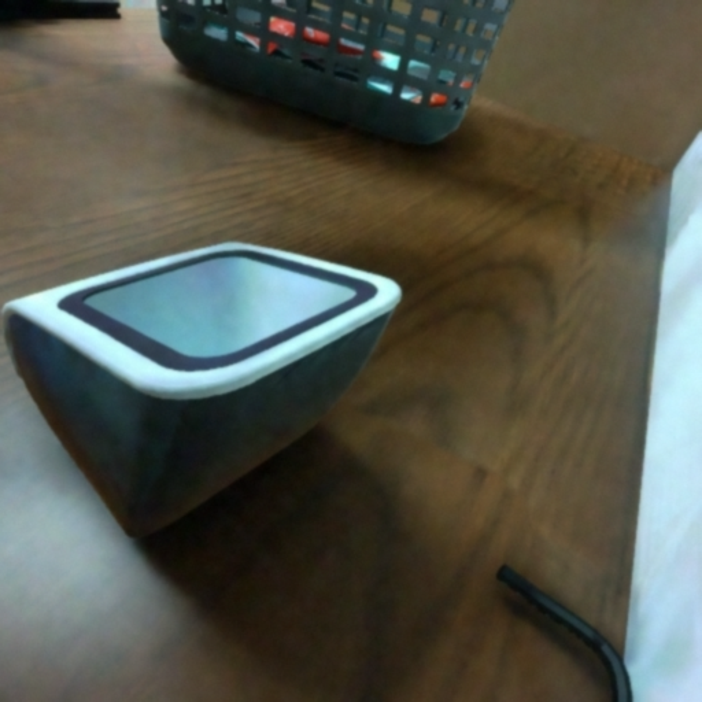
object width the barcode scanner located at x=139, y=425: 0.105 meters
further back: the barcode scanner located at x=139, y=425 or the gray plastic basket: the gray plastic basket
